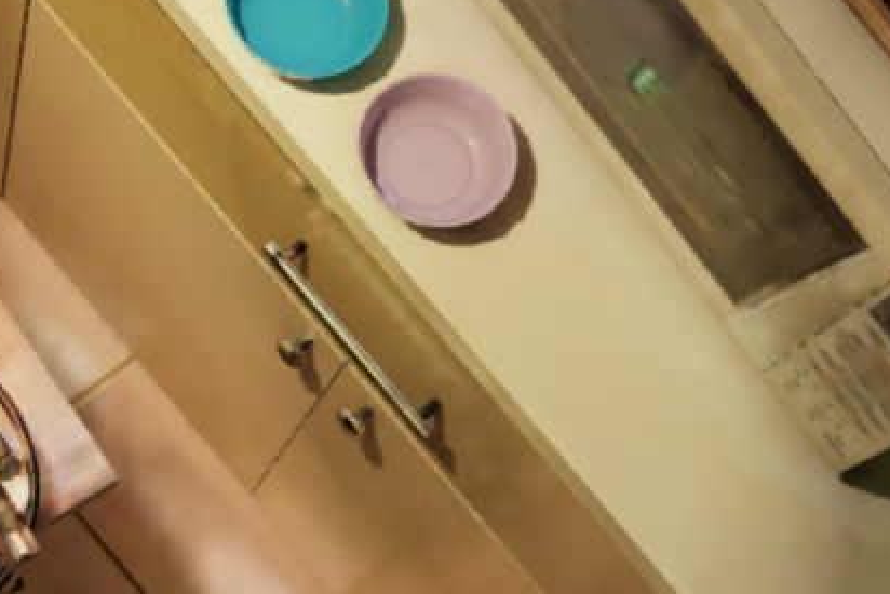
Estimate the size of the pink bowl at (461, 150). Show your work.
Physical size ≈ 11.7 cm
Edges: (356, 149), (518, 149)
Size in the image = 518 - 356 = 162 px
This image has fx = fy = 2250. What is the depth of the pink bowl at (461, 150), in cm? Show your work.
Depth = focal length × physical size / size in the image = 2250 × 11.7 / 162 = 162.5 cm
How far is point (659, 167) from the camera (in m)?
1.575
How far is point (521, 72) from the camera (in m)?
1.683
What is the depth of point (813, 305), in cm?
148.3
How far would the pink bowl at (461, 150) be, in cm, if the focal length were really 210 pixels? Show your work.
Depth = focal length × physical size / size in the image = 210 × 11.7 / 162 = 15.2 cm
